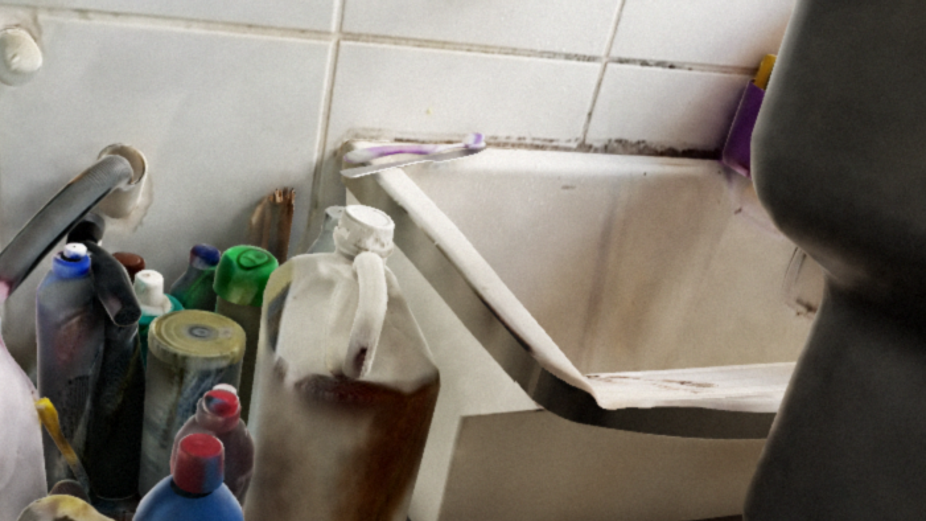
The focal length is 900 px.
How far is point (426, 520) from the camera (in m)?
0.866
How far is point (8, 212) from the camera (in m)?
0.836
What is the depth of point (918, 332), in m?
0.323
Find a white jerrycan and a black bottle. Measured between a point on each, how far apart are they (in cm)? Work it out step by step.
White jerrycan: at (357, 340), depth ≈ 65.5 cm
Black bottle: at (114, 425), depth ≈ 79.7 cm
Difference across the image ≈ 22.7 cm
Depth difference = 79.7 − 65.5 = 14.2 cm
Total distance = √(difference across the image² + depth difference²) = √(22.7² + 14.2²) = 26.8 cm
